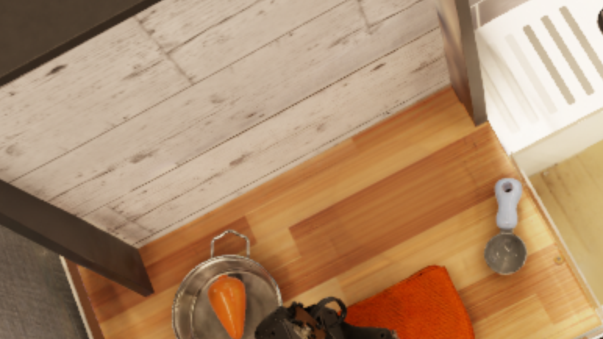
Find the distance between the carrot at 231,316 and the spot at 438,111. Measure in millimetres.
255 mm
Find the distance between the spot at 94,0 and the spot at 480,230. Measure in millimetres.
410 mm
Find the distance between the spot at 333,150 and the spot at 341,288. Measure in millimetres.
125 mm
